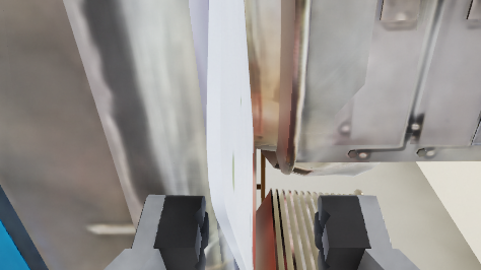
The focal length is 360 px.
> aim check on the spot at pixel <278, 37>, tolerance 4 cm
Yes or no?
yes
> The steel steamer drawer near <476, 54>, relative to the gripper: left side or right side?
right
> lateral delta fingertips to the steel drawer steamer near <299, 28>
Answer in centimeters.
right 1.9 cm
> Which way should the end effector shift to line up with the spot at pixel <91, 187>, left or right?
left
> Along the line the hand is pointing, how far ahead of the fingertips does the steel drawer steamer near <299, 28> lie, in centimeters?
10.1 cm
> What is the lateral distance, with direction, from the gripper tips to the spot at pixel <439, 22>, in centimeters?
right 11.7 cm
